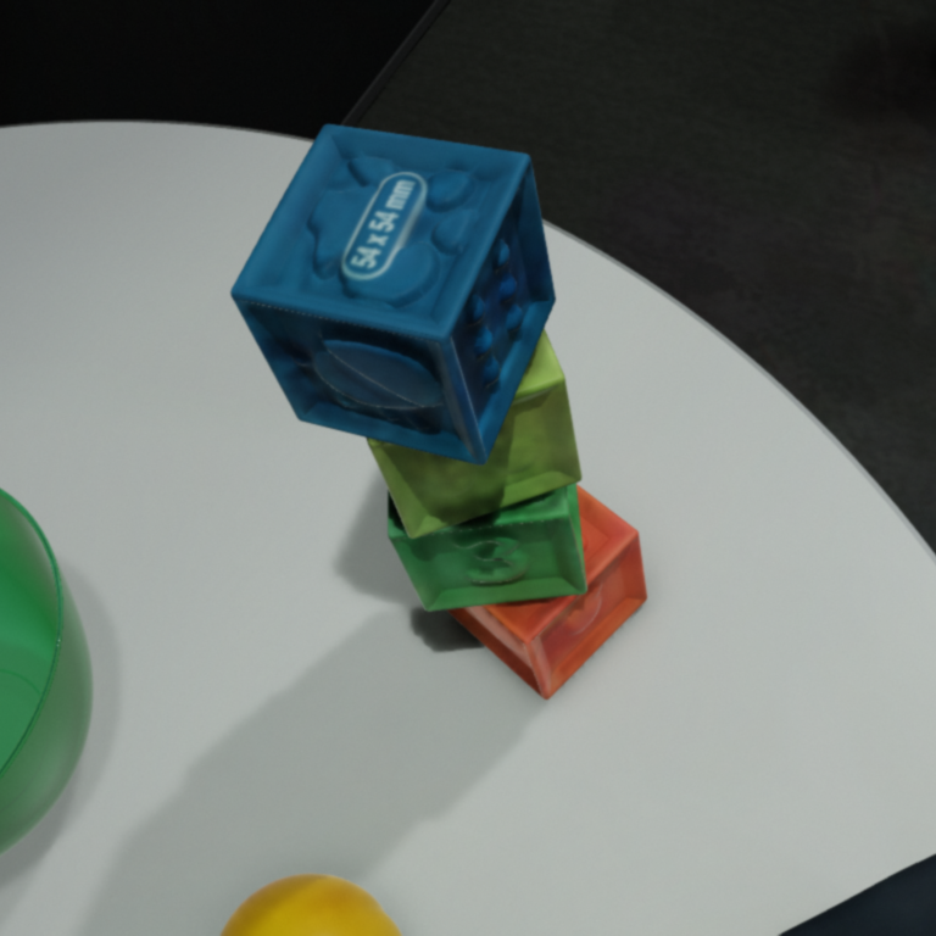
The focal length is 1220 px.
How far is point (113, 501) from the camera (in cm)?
52.3
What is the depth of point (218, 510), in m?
0.509
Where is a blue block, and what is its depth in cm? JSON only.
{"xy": [425, 287], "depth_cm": 26.8}
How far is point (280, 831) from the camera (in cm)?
43.3
